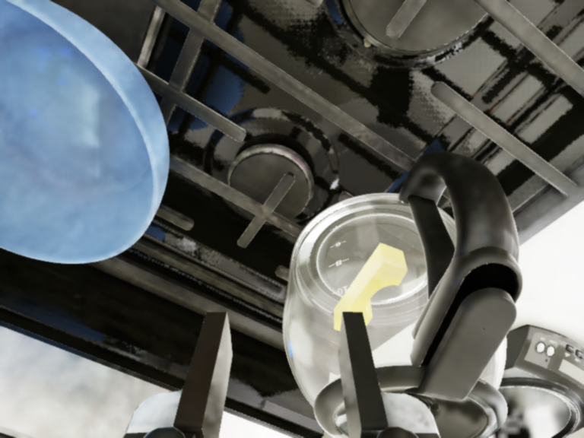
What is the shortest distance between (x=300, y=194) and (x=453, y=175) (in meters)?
0.16

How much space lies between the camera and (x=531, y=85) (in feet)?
0.88

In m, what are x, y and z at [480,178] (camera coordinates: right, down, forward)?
(0.097, -0.021, 0.183)

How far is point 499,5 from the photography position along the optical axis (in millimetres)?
201

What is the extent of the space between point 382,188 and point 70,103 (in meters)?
0.27

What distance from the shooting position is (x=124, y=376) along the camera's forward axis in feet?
1.01

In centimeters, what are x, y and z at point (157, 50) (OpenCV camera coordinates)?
(-10.8, -13.6, 28.6)

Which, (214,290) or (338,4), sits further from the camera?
(214,290)

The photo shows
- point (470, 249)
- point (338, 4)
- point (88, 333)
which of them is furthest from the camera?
point (88, 333)

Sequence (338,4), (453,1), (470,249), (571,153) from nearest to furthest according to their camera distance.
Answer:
(470,249) < (453,1) < (338,4) < (571,153)

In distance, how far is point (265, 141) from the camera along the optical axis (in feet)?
1.06

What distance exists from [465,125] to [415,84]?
0.05 m

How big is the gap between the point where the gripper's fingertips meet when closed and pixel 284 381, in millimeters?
323

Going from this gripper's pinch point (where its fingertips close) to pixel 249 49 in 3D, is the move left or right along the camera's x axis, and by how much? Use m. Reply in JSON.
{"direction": "left", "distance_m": 0.025}

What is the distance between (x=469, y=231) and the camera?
162 millimetres

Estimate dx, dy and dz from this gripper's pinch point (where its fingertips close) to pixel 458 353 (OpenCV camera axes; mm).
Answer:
(77, 22, 37)

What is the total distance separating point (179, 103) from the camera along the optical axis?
0.25 meters

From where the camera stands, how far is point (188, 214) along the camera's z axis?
1.260 feet

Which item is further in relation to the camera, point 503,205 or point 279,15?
point 279,15

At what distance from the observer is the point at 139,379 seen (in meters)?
0.31

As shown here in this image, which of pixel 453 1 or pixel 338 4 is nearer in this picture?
pixel 453 1

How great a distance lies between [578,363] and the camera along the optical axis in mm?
391

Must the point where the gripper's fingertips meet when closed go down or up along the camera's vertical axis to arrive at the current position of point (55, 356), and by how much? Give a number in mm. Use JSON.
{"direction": "down", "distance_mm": 74}

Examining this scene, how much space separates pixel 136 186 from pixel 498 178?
29.7 cm

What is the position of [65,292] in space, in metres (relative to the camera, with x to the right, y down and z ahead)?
(-0.220, 0.071, 0.344)

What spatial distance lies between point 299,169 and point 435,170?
126mm

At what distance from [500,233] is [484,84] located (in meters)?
0.18
